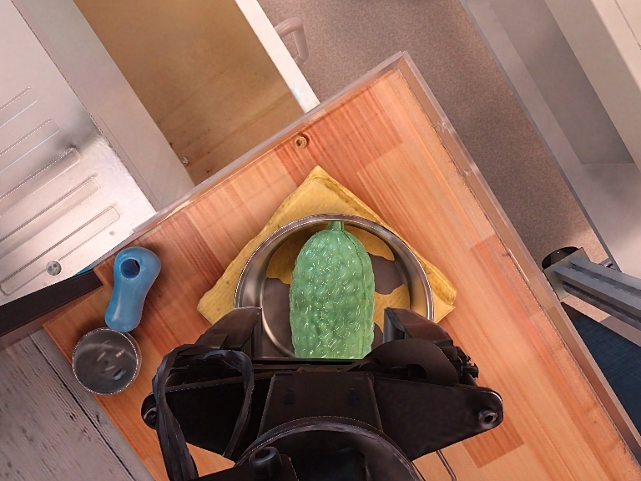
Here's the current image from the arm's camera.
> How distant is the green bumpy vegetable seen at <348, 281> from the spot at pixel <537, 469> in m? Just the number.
0.173
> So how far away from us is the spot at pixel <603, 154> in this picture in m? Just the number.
0.500
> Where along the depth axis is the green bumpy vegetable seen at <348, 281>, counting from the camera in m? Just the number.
0.213
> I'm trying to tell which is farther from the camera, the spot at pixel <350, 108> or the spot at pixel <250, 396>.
spot at pixel <350, 108>
